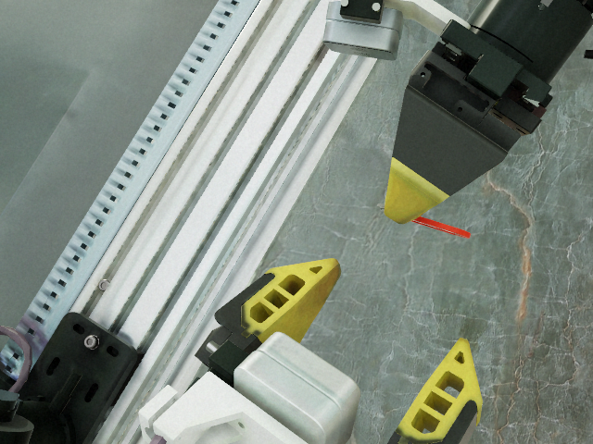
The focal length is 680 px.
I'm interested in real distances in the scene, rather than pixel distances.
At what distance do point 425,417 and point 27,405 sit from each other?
12.66 inches

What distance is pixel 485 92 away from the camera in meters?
0.35

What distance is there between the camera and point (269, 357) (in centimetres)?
24.8

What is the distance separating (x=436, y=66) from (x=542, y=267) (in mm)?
218

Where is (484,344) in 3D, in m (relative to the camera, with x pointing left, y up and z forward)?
(-0.136, -0.089, 0.492)

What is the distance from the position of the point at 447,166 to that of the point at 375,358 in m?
0.21

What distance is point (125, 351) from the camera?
52.8 cm

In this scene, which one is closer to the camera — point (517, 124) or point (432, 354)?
point (517, 124)

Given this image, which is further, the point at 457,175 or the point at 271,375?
the point at 457,175

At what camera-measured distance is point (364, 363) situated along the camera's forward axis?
507 millimetres

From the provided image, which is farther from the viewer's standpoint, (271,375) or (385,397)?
(385,397)

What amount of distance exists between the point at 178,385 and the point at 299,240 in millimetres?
152

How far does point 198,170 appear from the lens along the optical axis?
0.57 metres

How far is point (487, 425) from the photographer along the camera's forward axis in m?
0.48

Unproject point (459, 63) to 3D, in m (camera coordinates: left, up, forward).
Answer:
(-0.088, 0.086, 0.366)

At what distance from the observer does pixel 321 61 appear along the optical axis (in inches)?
22.34

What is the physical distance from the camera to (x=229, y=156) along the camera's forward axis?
56.6 centimetres
